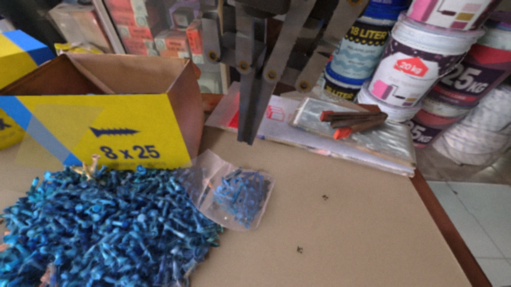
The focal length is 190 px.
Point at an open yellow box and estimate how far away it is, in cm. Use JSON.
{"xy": [153, 100], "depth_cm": 16.4}
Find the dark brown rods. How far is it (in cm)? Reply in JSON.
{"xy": [337, 119], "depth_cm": 26.9}
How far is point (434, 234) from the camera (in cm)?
19.9
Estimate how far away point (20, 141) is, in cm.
25.7
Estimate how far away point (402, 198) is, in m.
0.225
